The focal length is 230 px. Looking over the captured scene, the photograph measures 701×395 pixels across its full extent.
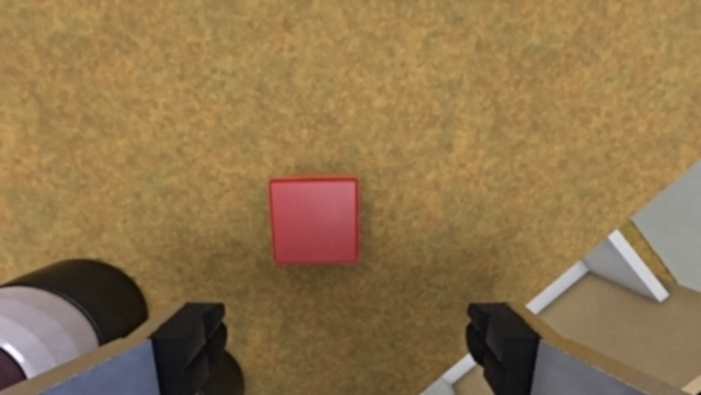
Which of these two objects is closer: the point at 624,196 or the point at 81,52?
the point at 81,52

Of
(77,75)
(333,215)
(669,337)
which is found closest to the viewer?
(333,215)

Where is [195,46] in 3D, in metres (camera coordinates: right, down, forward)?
(-0.076, -0.074, 0.114)

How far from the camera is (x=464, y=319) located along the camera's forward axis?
143mm

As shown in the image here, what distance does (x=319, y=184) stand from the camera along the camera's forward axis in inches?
3.56

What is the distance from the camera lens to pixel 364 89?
0.392ft

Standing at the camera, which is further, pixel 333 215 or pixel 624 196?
pixel 624 196

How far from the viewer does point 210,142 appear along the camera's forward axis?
4.77 inches

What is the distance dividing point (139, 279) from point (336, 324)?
4.56 inches

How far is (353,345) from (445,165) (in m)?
0.12

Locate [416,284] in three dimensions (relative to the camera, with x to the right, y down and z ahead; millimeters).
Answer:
(40, 52, 138)

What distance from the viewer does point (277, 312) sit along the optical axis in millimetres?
138

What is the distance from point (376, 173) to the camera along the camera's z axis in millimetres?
127

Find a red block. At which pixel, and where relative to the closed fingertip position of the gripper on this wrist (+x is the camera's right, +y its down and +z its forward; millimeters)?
[329, 229], offset (-7, -27, 18)

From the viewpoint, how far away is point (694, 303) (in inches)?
9.45

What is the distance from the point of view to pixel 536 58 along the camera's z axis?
0.12 meters

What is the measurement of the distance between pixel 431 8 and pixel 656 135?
14.4 cm

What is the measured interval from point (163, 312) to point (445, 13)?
0.546 ft
